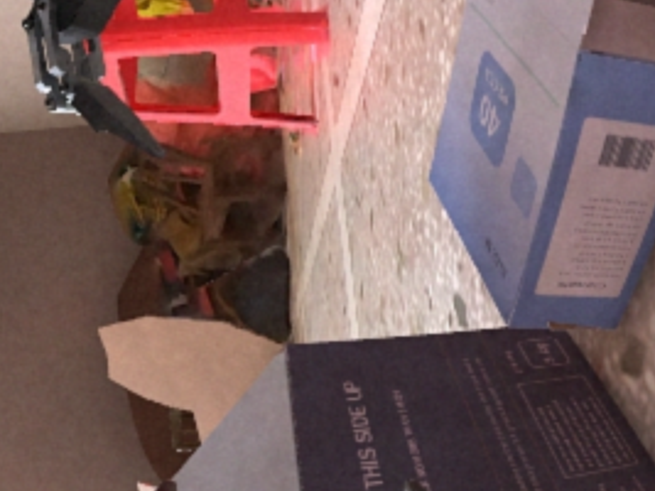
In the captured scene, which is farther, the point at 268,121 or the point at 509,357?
the point at 268,121

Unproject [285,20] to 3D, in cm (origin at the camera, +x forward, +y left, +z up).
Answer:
(115.0, 7.4, 40.9)

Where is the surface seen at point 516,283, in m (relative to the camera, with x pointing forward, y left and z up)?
(0.272, -0.080, -0.016)

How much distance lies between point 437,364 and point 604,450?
0.306 feet

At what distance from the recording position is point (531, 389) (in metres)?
0.30

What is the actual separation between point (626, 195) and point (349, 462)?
0.15 metres

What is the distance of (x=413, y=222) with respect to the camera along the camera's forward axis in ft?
2.20

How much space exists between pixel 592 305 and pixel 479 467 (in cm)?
8.8

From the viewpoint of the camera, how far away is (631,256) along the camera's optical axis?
25.9cm

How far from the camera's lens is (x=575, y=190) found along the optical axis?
23.6cm

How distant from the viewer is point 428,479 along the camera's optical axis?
9.96 inches

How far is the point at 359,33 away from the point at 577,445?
72.4cm

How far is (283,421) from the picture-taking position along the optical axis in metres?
0.29

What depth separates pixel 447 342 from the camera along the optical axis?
0.34 metres

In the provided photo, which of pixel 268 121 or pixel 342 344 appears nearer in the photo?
pixel 342 344

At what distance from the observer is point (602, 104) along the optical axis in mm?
211

